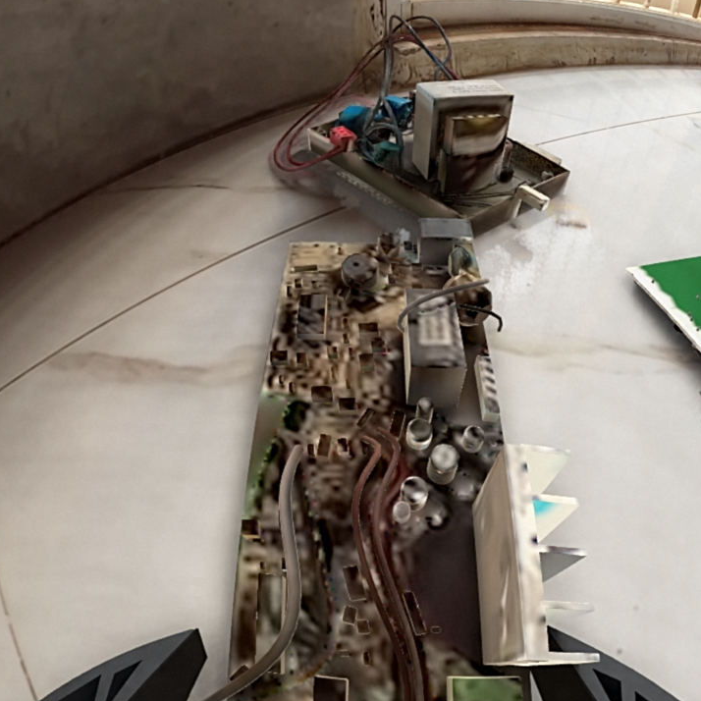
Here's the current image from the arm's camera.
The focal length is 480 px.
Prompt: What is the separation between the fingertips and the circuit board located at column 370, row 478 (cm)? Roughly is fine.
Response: 5 cm

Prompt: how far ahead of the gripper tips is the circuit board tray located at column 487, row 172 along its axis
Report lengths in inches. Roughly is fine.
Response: 6 in

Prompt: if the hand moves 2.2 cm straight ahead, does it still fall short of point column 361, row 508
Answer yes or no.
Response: yes

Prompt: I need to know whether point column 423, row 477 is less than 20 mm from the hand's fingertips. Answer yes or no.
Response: no

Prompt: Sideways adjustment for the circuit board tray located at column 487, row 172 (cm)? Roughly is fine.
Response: 6 cm to the right

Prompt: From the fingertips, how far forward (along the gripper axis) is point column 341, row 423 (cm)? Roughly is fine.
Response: 5 cm

